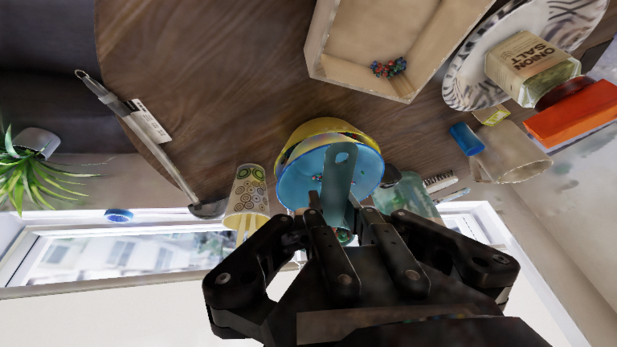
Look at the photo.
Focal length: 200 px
The estimated depth of the red capped spice bottle at column 523, row 79 from the camera is nine inches.
In the comparison between the patterned paper cup at column 251, row 185 and the ladle at column 131, row 113, the closer to the camera is the ladle.
Measured from the camera, the spot at column 306, row 242 is five inches away.
